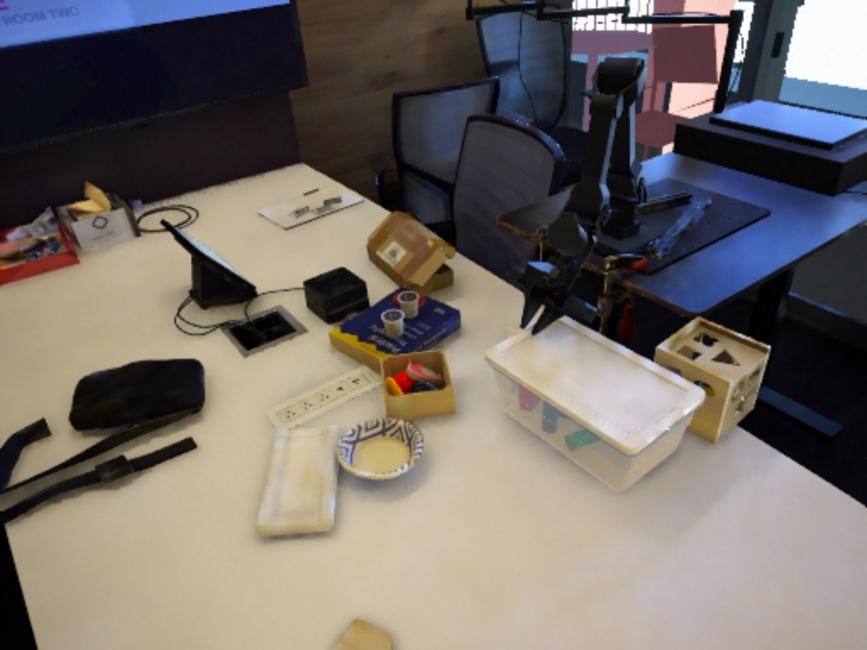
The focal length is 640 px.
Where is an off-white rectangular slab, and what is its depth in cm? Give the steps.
Position in the image: (591, 371)
Endpoints: (510, 337), (675, 426)
Size in the image = √((675 − 510)² + (426 − 337)²) = 187 px
True size ≈ 33.4 cm
Depth = focal length × true size ÷ size in the image = 640 × 33.4 ÷ 187 = 114.3 cm
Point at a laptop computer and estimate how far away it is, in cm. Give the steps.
Position in the image: (767, 126)
Endpoints: (726, 111), (858, 137)
Size in the image = √((858 − 726)² + (137 − 111)²) = 135 px
True size ≈ 34.8 cm
Depth = focal length × true size ÷ size in the image = 640 × 34.8 ÷ 135 = 165.0 cm
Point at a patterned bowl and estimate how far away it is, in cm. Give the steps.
Position in the image: (376, 456)
Endpoints: (337, 448), (422, 448)
Size in the image = 422 − 337 = 85 px
True size ≈ 15.0 cm
Depth = focal length × true size ÷ size in the image = 640 × 15.0 ÷ 85 = 112.9 cm
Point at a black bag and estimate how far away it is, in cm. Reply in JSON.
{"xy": [121, 395], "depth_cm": 125.0}
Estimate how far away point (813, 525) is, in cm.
98.6
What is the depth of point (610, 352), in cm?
116.8
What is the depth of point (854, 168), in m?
1.598
